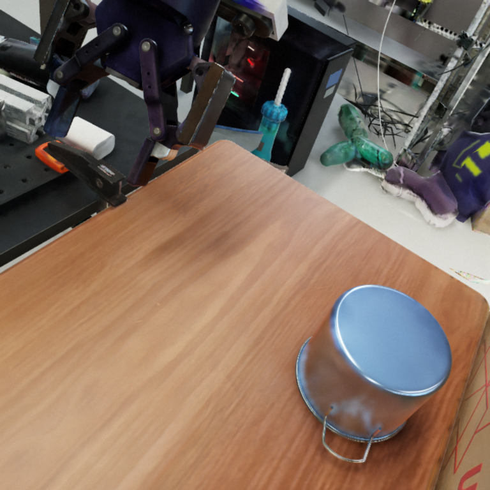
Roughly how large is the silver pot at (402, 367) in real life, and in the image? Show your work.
Actual size ≈ 11.3 cm
Opposite edges: (316, 419), (424, 306)
Size in pixels = √((424 - 316)² + (419 - 306)²) = 156 px
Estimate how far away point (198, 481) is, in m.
0.296
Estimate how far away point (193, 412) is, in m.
0.326
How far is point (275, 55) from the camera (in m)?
1.625
